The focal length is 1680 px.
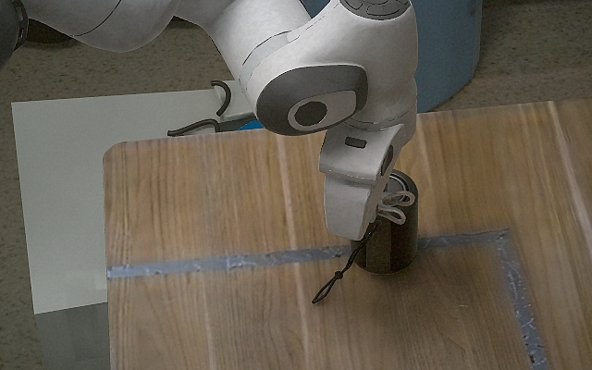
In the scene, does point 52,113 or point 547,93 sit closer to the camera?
point 52,113

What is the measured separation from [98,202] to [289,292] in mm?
959

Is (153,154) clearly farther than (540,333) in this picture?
Yes

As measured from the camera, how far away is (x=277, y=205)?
2.02 metres

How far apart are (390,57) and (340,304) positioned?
0.40 metres

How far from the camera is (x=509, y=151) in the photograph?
207.1cm

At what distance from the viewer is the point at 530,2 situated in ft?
11.81

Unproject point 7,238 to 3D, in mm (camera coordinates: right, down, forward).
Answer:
(-546, 101, 3178)

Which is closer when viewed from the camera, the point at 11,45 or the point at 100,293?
the point at 11,45

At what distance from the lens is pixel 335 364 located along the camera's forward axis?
185.1 cm

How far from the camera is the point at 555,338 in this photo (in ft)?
6.12

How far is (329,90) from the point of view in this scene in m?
1.59

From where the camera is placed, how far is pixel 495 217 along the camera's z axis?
6.543ft

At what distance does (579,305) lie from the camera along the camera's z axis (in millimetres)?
1897

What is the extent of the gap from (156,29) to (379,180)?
0.32 m

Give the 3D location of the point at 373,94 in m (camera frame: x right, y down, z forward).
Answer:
(0.075, -0.088, 1.638)

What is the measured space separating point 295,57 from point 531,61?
1.95 meters
